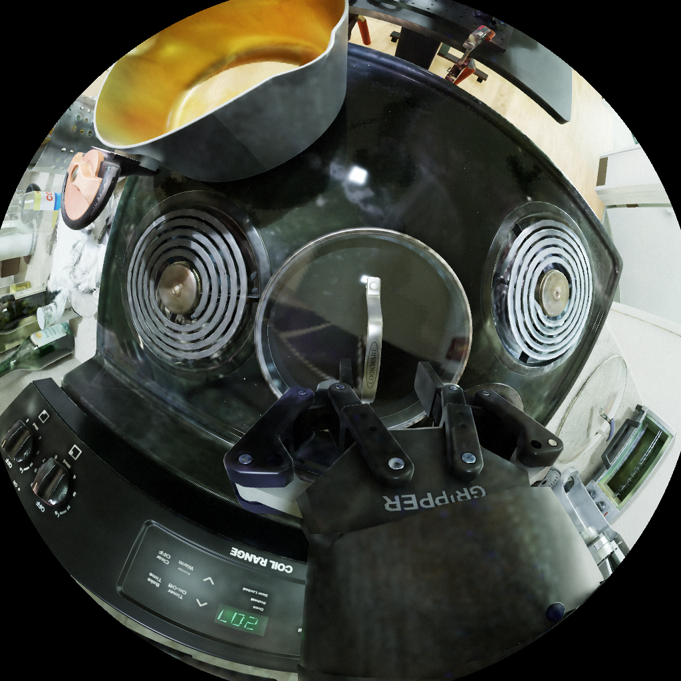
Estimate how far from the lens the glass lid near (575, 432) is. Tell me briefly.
Measured from the camera, the glass lid near (575, 432) is 35.1 centimeters away.
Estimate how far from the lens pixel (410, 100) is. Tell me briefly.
Measured from the camera, pixel (410, 100) is 17.9 centimeters away.
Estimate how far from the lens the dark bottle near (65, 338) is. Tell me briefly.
Measured from the camera, the dark bottle near (65, 338) is 29.5 centimeters away.
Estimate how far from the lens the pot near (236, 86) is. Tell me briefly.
Measured from the camera, the pot near (236, 86) is 16.0 centimeters away.
